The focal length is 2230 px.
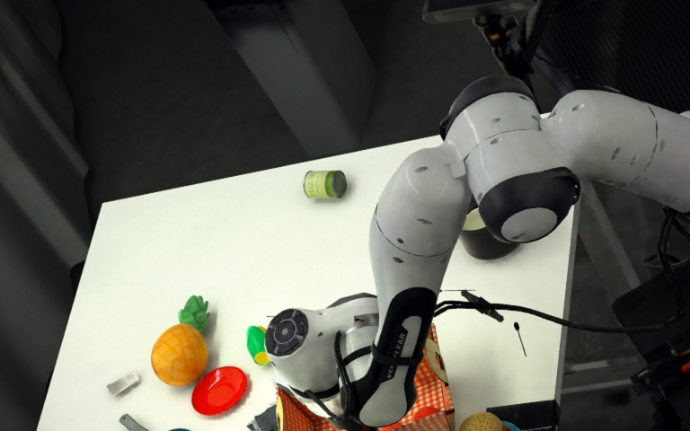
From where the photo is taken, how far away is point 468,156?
8.810 ft

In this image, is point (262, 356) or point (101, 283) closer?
point (262, 356)

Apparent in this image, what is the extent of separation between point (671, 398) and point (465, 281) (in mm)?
453

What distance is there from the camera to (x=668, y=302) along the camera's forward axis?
10.753ft

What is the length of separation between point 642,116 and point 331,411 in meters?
0.644

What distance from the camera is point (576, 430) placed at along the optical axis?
4.210 m

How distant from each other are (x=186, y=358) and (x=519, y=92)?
3.348 feet

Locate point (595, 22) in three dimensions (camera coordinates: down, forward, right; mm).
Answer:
(-372, 4302, 483)

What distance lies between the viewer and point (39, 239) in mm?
4980

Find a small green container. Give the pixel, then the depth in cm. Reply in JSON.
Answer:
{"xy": [317, 180], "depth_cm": 372.4}

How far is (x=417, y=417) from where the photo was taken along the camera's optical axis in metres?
3.235

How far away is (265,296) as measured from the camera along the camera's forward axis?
3.650 meters

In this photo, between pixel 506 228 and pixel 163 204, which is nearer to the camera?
pixel 506 228

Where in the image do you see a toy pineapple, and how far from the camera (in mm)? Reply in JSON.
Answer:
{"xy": [184, 354], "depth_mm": 3538}

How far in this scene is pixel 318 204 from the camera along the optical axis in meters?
3.752

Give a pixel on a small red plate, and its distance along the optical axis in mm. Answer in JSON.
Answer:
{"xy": [232, 380], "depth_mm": 3545}

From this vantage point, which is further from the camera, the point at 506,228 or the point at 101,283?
the point at 101,283

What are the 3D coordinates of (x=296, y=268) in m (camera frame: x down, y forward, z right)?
(0.086, 3.666, -0.079)

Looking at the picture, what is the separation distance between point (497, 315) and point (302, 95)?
1978 mm

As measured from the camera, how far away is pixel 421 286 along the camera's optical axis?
9.103 feet
